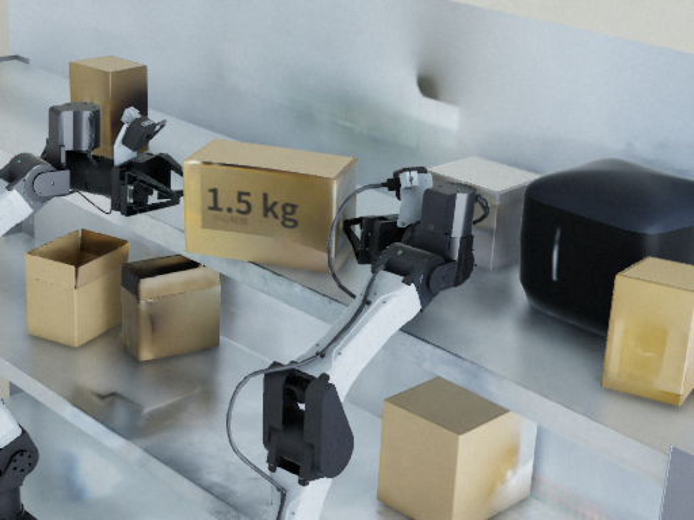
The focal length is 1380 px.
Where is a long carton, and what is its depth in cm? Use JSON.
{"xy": [289, 195], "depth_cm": 186.0}
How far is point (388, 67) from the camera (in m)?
2.194
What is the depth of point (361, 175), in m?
2.293
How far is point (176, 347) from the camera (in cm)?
255.9
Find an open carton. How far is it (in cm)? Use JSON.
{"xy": [86, 276], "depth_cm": 254.8}
